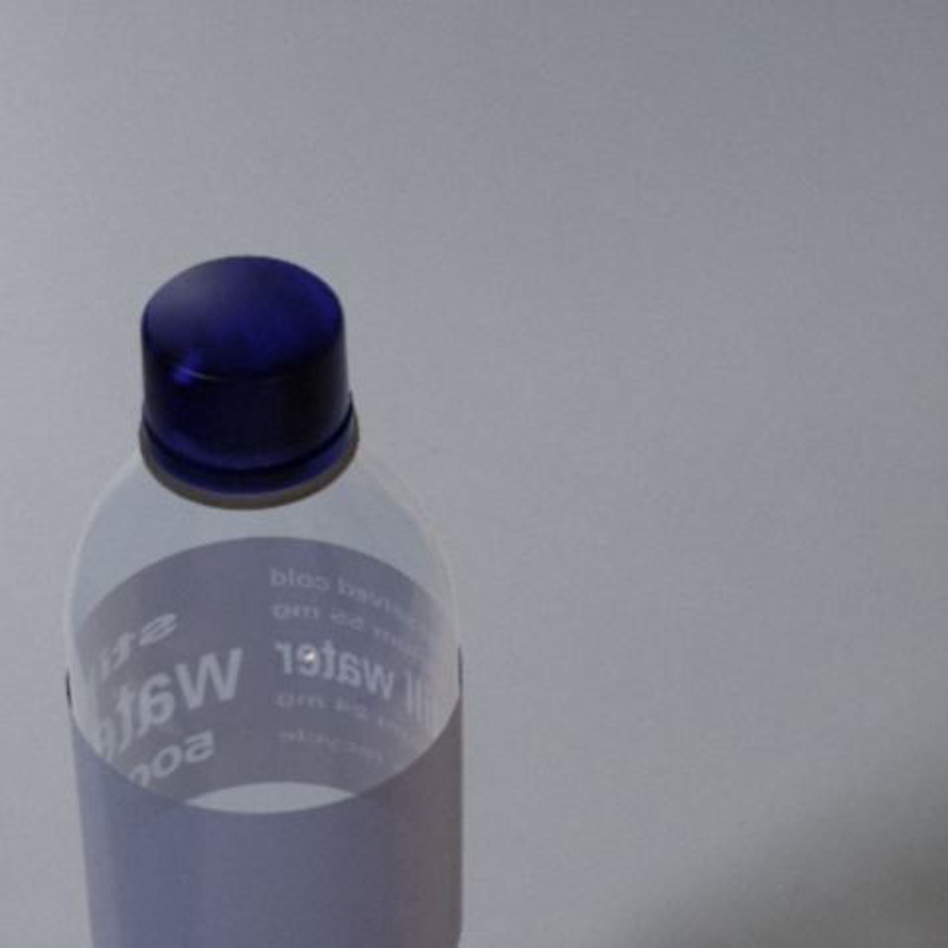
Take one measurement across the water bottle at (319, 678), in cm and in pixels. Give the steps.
Real span ≈ 6.0 cm
Opposite edges: (67, 678), (461, 678)
Span in the image = 461 - 67 = 394 px
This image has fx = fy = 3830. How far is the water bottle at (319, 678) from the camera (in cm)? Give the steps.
Distance from the camera = focal length * real span / span in the image = 3830 * 6.0 / 394 = 58.3 cm
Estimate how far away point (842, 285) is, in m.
0.909
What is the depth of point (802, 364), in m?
0.888
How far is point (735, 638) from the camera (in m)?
0.820
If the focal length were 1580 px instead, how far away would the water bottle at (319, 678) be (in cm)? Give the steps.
Distance from the camera = focal length * real span / span in the image = 1580 * 6.0 / 394 = 24.1 cm
